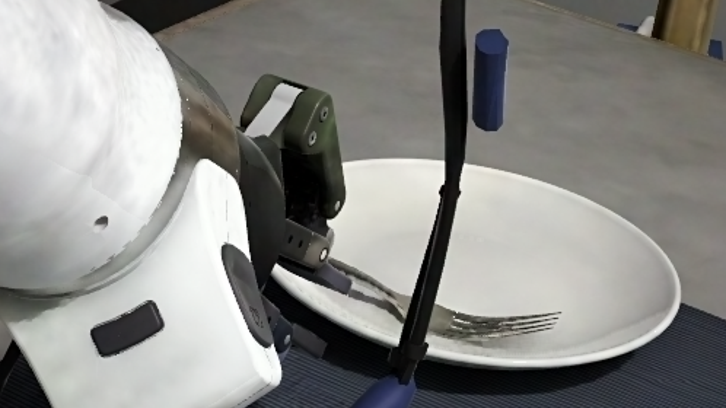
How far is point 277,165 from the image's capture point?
708 millimetres

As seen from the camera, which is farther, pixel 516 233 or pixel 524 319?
pixel 516 233

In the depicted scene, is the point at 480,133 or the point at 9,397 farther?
the point at 480,133

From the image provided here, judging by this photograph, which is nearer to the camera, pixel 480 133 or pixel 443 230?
pixel 443 230

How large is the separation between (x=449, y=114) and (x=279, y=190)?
0.103 metres

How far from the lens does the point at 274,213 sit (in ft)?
2.179

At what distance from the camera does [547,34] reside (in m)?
1.290

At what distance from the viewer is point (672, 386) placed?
2.949 ft

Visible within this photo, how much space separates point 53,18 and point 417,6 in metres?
0.803

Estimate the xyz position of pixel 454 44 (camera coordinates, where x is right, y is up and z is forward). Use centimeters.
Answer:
(2.5, 4.4, 57.0)

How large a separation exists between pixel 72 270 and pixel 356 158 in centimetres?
51.4

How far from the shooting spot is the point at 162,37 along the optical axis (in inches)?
47.08

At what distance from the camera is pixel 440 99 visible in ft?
3.831

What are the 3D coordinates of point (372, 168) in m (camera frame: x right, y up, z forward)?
(0.005, 0.018, 1.006)

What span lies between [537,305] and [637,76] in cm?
35.0

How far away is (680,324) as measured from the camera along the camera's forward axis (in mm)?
953

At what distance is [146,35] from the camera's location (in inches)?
23.07
